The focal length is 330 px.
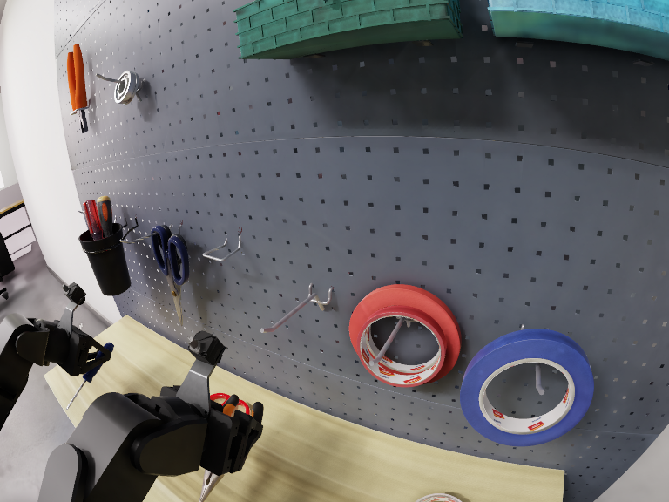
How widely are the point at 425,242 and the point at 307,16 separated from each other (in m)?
0.20

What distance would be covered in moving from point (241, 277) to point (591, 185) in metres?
0.39

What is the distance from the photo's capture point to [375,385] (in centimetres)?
37.5

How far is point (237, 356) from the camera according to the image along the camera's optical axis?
1.659 feet

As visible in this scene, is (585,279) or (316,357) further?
(316,357)

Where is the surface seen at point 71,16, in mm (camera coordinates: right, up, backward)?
(-541, 482, -387)

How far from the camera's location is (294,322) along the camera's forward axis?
393 mm

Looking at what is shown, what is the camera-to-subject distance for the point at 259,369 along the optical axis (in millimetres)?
489

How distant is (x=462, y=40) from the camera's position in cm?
18.5

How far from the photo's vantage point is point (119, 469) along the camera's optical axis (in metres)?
0.17

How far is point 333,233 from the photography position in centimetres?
30.9

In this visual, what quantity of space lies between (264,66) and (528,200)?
0.26 metres

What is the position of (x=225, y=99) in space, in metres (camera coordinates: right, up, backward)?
(-0.114, 0.158, -0.303)

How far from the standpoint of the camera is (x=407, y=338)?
0.32 metres

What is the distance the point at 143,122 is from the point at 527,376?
569mm

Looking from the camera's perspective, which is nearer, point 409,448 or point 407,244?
point 407,244

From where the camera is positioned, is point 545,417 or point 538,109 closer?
point 538,109

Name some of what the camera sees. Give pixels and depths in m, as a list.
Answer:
- red tape roll [429,374]: 0.284 m
- bearing [128,93]: 0.331 m
- blue handled scissors [175,291]: 0.447 m
- pliers [72,69]: 0.406 m
- blue tape roll [578,377]: 0.181 m
